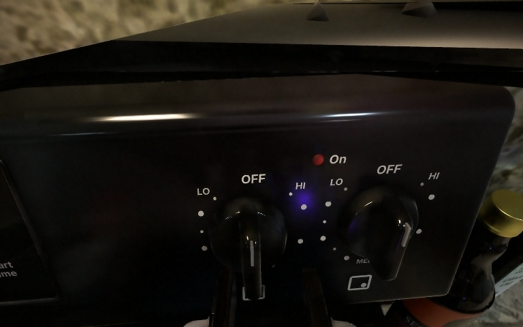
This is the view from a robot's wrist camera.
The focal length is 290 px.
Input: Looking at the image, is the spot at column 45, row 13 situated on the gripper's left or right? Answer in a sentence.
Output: Aligning the TCP with the spot at column 45, row 13 requires a shift to the left.
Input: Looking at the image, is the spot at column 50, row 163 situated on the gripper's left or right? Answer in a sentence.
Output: Aligning the TCP with the spot at column 50, row 163 requires a shift to the left.
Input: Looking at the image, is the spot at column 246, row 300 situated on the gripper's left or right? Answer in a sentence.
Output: Aligning the TCP with the spot at column 246, row 300 requires a shift to the left.
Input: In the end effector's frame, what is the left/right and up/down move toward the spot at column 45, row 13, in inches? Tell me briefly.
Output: The gripper should go 4.9 inches left and 4.9 inches up.
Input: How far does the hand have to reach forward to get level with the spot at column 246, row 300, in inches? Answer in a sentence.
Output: In the gripper's forward direction, the gap from the tips to the spot at column 246, row 300 measures 1.4 inches.
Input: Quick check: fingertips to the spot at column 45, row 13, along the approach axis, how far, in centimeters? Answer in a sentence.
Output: Moving straight along its axis, the tool tip reaches the level of the spot at column 45, row 13 after 7.6 centimeters.
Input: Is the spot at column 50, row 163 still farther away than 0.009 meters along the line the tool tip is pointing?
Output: yes
